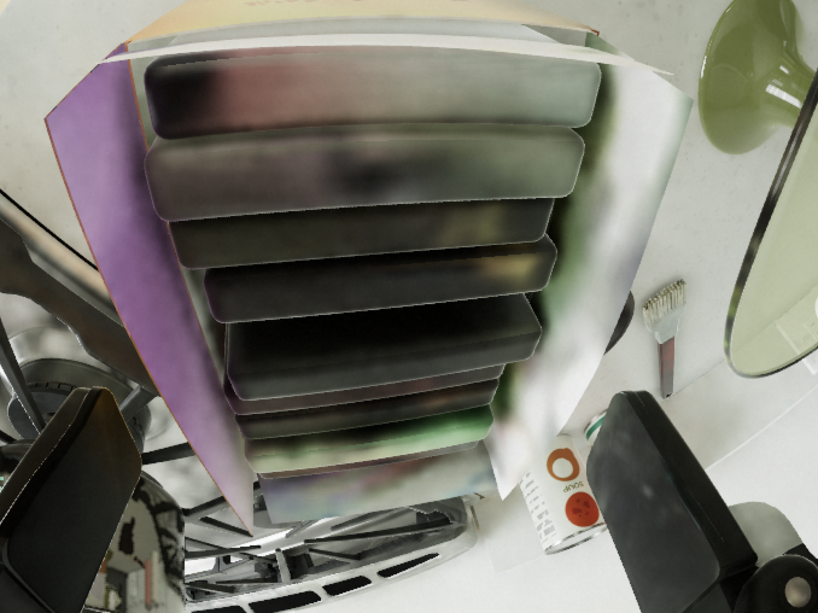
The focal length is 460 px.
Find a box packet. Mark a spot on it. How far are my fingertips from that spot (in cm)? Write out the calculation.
Where the fingertips would meet: at (361, 397), depth ≈ 8.5 cm
Box packet: at (518, 156), depth ≈ 7.3 cm
Forward = object depth − fingertip depth = 7.3 − 8.5 = -1.2 cm
Right of the fingertips ≈ 2.6 cm
Down from the fingertips ≈ -4.3 cm
Total distance = √(forward² + right² + down²) = √((-1.2)² + 2.6² + (-4.3)²) = 5.2 cm
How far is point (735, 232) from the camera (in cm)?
28.9
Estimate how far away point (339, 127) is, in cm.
7.0
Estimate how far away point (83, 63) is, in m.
0.148
